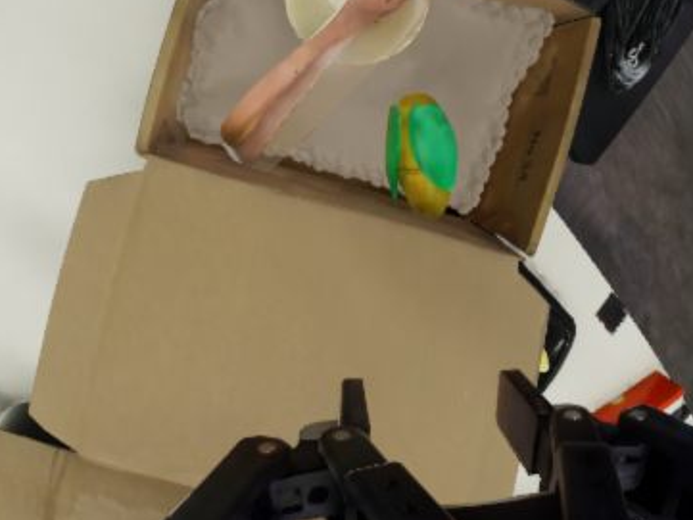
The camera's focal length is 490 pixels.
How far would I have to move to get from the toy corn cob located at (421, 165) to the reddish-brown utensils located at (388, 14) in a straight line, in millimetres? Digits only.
94
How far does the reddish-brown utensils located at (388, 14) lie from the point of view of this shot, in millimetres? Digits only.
240
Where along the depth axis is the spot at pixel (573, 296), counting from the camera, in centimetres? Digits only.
48.1
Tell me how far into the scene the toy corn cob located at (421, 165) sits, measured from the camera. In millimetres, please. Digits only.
294
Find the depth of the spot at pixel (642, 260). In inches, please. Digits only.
60.5
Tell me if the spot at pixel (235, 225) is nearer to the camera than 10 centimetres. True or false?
False.
